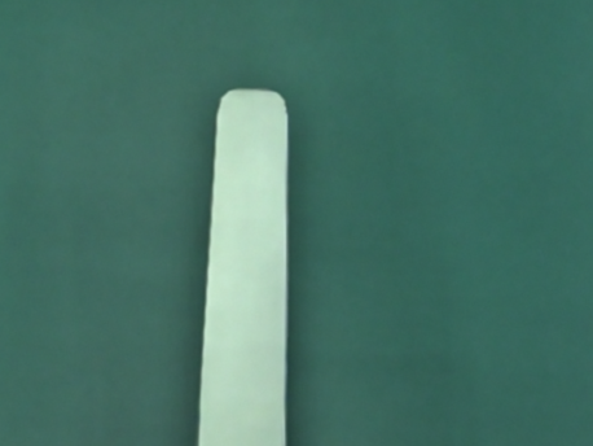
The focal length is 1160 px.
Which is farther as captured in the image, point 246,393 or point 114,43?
point 114,43

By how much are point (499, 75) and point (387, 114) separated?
1.6 cm

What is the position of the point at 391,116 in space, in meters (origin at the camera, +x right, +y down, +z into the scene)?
(0.012, -0.013, 0.142)

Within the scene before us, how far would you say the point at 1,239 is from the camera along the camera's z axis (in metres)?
0.132

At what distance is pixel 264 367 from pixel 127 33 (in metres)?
0.049

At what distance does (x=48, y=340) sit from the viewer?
4.99 inches

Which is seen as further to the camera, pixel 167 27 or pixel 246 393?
pixel 167 27

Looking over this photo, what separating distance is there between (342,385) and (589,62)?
5.4 cm

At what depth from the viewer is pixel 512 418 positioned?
126 mm

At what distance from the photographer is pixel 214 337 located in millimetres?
123

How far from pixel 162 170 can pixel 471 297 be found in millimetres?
39

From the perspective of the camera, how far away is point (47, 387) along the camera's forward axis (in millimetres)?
125

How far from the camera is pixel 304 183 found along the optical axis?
0.137 metres

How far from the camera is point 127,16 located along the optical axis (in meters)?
0.146

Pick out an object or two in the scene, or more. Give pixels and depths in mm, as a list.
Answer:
- silver metal tweezers (228, 402): 119 mm

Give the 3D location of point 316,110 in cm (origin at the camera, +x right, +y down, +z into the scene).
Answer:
(0.2, -1.4, 14.2)

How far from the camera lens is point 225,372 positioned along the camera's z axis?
121 mm
